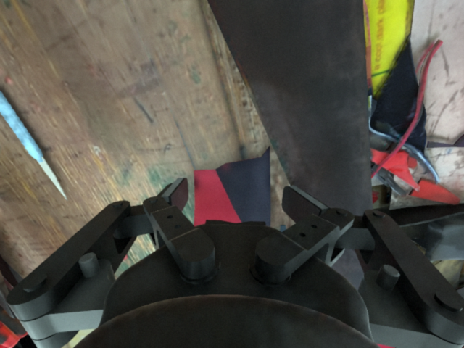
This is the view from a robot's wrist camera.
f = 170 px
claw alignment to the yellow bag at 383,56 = right 12.6 centimeters and up 10.8 centimeters
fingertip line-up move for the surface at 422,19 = right 14.6 centimeters and up 13.2 centimeters
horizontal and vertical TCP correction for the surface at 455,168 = right 24.1 centimeters and up 0.5 centimeters
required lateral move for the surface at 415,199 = right
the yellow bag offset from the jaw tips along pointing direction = 3.7 centimeters
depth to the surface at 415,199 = 20.9 centimeters
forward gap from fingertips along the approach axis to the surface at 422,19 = 3.4 centimeters
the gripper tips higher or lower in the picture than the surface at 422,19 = lower
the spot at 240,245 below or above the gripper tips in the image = below
